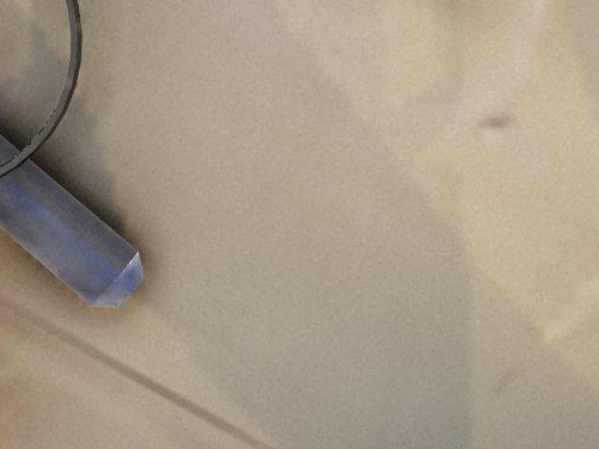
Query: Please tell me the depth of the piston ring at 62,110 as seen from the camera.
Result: The piston ring at 62,110 appears at a camera distance of 18.7 cm.
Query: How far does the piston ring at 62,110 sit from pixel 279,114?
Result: Going straight from pixel 279,114 to the piston ring at 62,110 covers 4.2 cm.
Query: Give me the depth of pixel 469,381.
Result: Pixel 469,381 sits 21.8 cm from the camera.
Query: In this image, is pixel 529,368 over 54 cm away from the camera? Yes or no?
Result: No.
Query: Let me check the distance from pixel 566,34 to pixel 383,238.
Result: A string stretched from pixel 566,34 to pixel 383,238 would measure 5.1 cm.
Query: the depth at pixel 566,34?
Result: Pixel 566,34 is at a depth of 20.5 cm.
